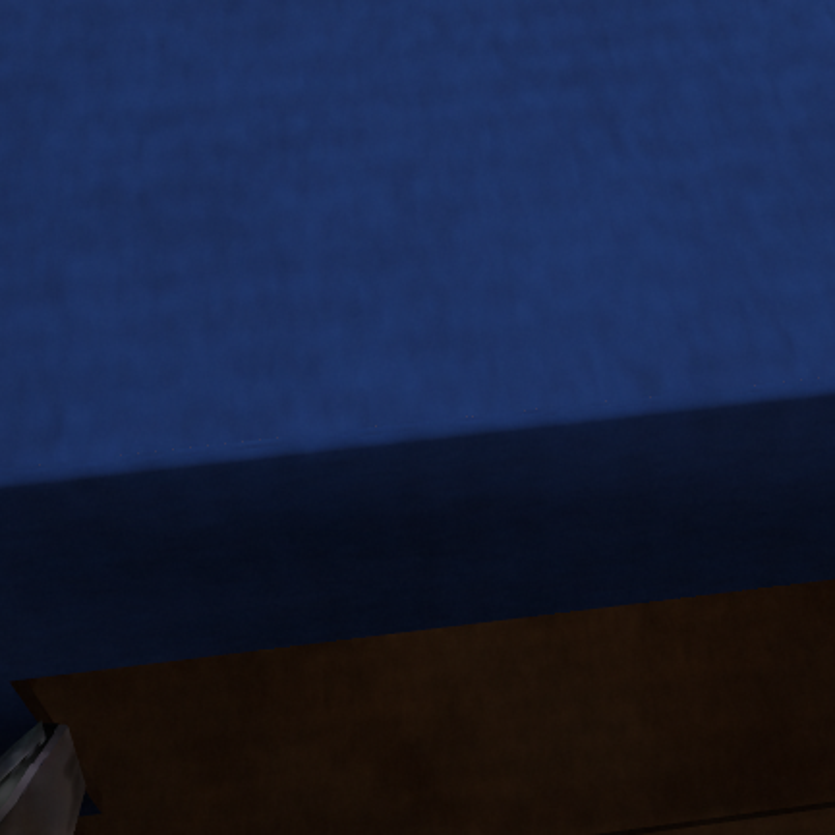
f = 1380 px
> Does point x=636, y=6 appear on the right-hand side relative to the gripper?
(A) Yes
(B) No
A
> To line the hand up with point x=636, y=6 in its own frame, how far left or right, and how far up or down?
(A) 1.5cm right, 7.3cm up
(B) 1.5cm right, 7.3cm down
A
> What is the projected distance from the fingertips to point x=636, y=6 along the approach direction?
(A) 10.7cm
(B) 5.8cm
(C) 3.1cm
C
